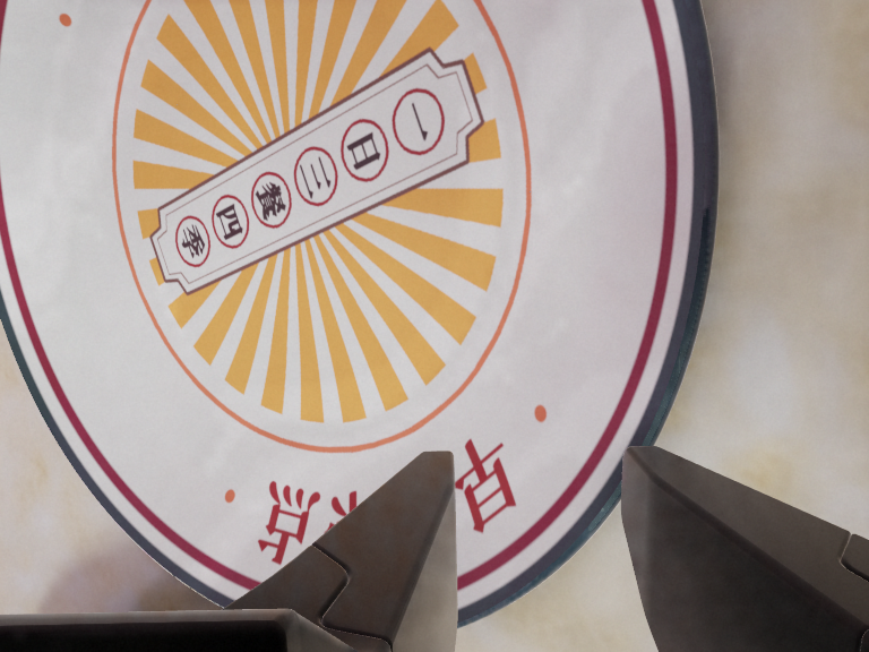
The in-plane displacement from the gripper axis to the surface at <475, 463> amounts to 5 mm left and 22 mm down.
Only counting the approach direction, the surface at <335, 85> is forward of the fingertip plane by 86 mm.
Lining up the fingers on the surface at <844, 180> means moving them 53 mm right and 36 mm up.
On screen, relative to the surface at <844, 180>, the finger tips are lower.
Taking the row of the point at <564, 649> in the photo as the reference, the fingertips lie above it.
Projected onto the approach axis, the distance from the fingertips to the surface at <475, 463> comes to 53 mm.
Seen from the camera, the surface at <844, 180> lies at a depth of 133 mm.
